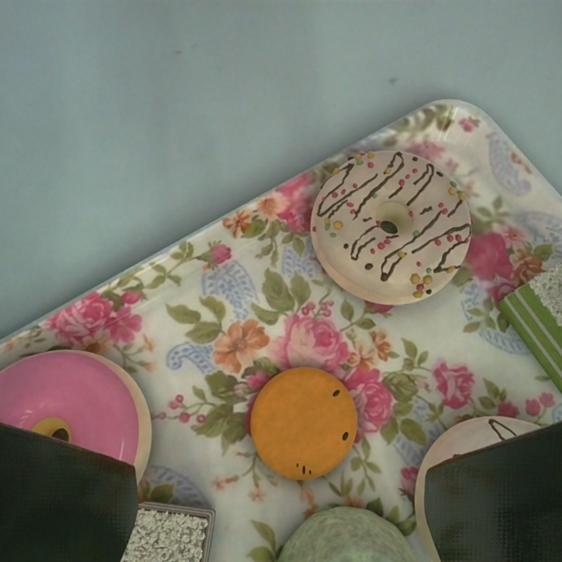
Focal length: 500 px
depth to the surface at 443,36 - 0.286 m
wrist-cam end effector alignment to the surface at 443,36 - 0.094 m right; 0.118 m up
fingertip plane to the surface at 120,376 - 0.091 m
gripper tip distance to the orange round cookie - 0.105 m
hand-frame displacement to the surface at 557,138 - 0.148 m right; 0.062 m up; 0.187 m forward
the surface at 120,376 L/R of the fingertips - left
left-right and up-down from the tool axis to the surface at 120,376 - 0.062 m left; 0.028 m down
